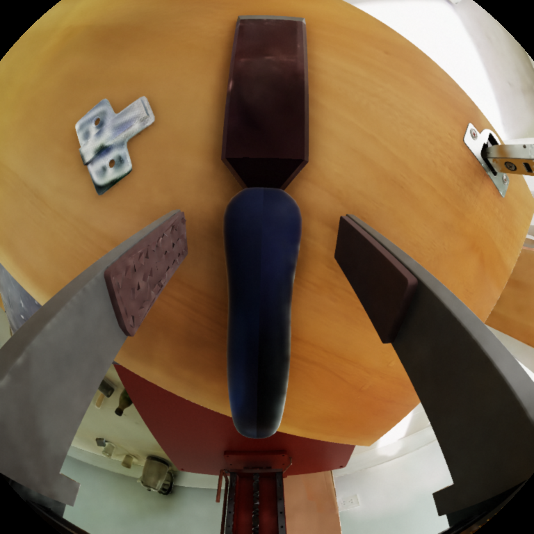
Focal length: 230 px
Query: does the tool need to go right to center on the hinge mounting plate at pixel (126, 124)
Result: No.
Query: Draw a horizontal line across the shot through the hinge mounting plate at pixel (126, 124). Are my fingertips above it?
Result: No.
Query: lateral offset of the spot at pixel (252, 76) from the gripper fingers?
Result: 0.2 inches to the left.
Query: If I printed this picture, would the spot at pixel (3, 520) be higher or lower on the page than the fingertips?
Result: Lower.
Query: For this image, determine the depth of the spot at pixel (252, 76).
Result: 3.2 inches.
